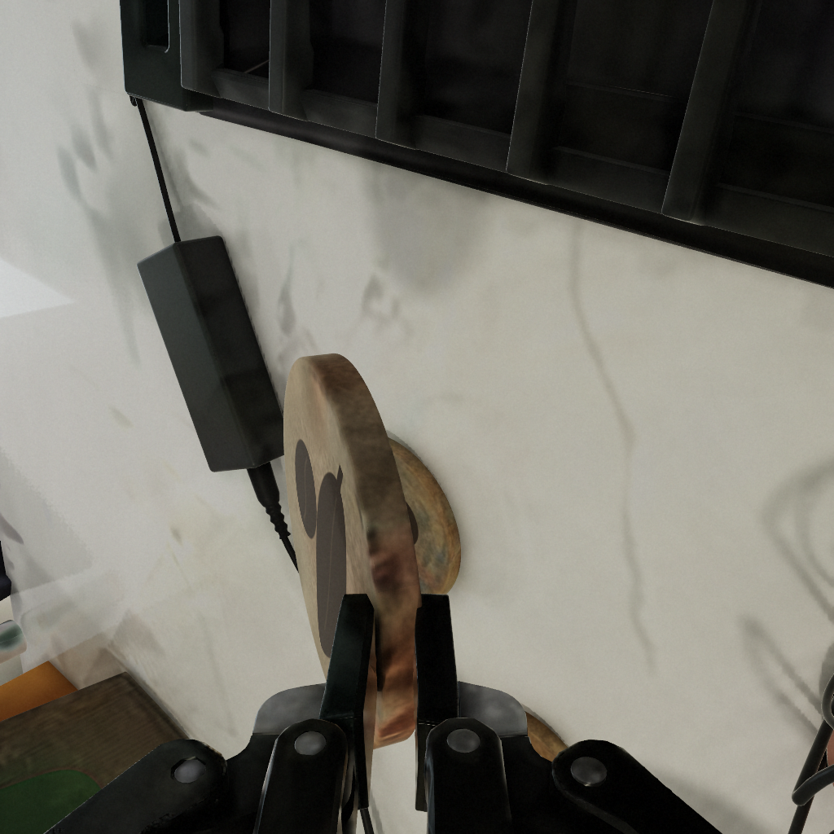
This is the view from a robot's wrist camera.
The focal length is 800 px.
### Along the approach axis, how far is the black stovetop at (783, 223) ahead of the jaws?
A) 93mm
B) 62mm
A)

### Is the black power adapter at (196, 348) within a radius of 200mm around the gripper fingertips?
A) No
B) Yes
A)

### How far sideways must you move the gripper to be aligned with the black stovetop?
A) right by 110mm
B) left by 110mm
A)

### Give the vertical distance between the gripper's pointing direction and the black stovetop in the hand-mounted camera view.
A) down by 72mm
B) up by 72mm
B)

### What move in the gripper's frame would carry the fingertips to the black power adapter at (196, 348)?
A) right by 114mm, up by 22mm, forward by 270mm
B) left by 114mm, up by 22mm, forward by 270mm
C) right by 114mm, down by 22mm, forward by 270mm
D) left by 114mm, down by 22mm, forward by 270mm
D)

